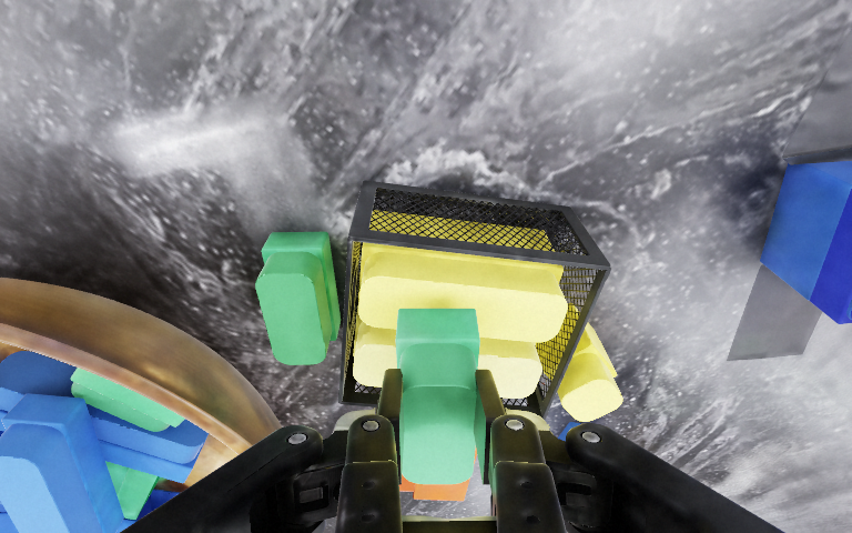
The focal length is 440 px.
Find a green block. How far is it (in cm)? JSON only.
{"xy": [440, 348], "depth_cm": 16.2}
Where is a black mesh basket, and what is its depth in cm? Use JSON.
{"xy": [590, 250], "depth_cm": 19.5}
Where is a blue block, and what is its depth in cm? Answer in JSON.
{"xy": [176, 454], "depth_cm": 28.8}
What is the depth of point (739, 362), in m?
0.301
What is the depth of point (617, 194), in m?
0.233
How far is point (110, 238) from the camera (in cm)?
24.1
